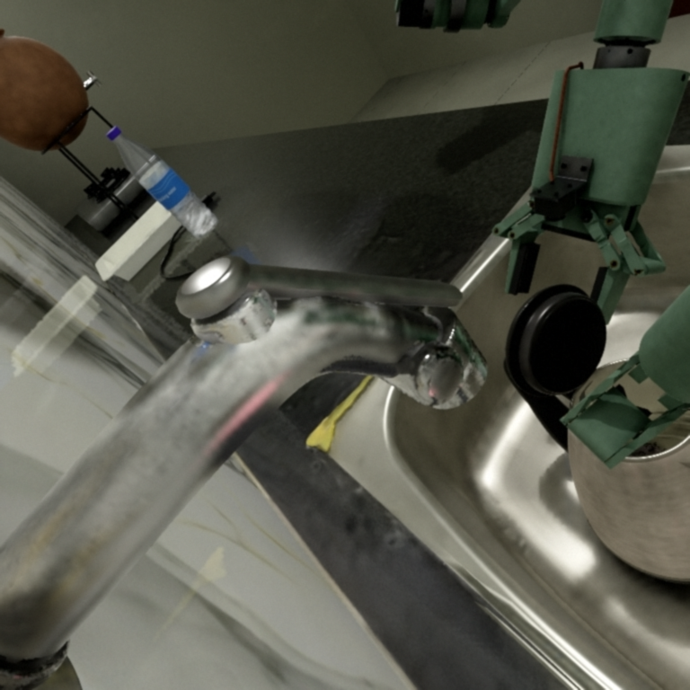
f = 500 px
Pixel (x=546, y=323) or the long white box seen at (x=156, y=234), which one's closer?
Pixel (x=546, y=323)
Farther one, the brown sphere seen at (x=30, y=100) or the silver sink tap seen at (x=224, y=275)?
The brown sphere
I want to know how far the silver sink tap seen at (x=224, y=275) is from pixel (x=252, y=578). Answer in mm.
252 mm
